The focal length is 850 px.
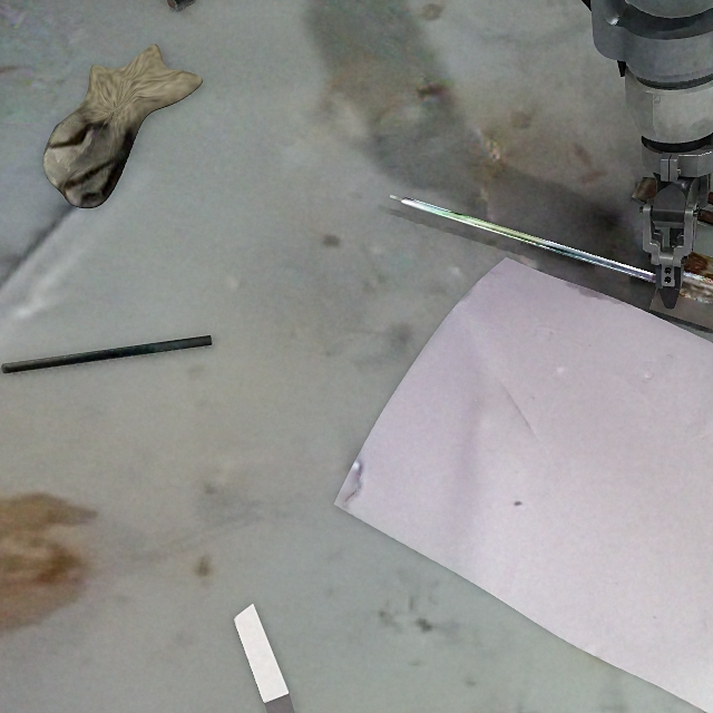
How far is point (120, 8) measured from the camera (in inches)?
40.95

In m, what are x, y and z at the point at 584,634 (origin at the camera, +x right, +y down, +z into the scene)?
(0.164, 0.200, 0.614)

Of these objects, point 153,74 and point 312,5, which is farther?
point 312,5

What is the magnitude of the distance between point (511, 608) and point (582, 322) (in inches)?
10.54

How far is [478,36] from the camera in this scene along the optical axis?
0.984 metres

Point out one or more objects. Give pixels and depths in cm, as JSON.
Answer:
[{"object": "black rod", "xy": [164, 348], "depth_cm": 75.7}, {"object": "blade scraper", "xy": [274, 679], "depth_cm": 60.6}, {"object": "dirty beige rag", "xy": [93, 139], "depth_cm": 89.5}]

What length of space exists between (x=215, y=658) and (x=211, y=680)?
1.5 cm

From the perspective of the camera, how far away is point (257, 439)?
0.713m

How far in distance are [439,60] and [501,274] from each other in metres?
0.312

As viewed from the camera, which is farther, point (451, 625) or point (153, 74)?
point (153, 74)

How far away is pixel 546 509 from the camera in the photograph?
66.7 cm

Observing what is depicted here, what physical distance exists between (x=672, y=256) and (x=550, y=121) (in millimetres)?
284

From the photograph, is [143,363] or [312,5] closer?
[143,363]

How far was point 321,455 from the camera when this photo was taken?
0.703 m

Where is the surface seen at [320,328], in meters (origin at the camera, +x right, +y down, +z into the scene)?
(-0.033, -0.026, 0.772)

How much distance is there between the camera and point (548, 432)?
2.306 feet

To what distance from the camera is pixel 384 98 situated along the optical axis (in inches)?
36.75

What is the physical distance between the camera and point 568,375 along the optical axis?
731 millimetres
